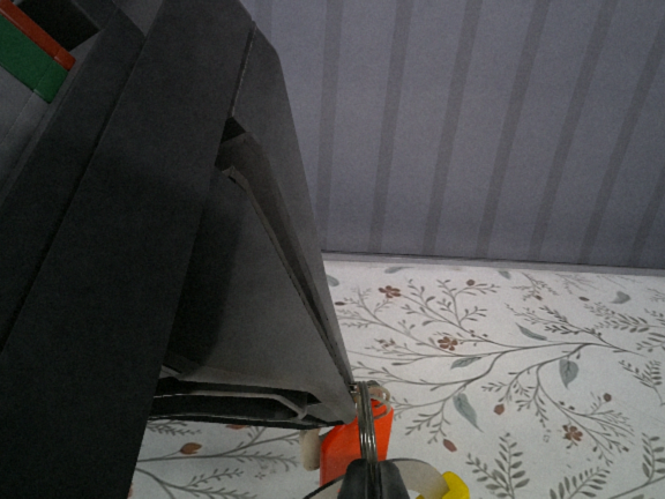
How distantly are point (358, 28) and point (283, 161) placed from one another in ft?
1.319

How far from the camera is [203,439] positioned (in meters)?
0.314

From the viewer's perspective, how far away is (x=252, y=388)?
2.95 inches

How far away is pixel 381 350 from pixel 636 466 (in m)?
0.181

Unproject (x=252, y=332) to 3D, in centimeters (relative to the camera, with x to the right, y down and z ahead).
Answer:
(-0.8, 0.9, 5.5)

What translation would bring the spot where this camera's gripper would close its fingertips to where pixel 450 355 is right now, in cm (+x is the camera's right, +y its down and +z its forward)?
(8.2, 3.4, 29.1)

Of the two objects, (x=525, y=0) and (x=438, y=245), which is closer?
(x=525, y=0)

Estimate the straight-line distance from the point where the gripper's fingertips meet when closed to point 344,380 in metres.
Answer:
0.021

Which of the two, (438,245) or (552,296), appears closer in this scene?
(552,296)

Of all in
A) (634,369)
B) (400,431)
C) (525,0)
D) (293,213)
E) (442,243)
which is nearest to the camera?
(293,213)

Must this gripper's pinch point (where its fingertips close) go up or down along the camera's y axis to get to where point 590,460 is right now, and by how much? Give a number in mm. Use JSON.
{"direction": "down", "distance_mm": 86}

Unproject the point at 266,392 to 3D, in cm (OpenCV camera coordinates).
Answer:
(-1.0, 2.2, 8.0)

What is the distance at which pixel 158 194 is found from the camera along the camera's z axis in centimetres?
4.3

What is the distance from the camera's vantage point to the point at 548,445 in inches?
12.68

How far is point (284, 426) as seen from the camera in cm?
11.3

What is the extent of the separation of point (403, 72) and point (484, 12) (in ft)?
0.267

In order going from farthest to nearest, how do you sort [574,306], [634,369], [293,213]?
[574,306], [634,369], [293,213]

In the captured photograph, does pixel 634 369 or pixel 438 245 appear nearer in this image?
pixel 634 369

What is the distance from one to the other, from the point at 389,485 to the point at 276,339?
42 mm

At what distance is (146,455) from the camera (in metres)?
0.303

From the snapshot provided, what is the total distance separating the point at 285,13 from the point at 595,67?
27.4cm

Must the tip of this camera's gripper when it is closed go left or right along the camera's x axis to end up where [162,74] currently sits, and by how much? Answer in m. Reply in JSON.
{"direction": "left", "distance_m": 0.023}

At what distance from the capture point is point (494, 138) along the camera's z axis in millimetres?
481

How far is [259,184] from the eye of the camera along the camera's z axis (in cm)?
6.4

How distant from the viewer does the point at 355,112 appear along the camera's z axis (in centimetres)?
46.9

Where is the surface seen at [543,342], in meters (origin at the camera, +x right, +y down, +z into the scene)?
(0.170, 0.075, 0.408)

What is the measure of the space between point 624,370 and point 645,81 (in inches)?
10.29
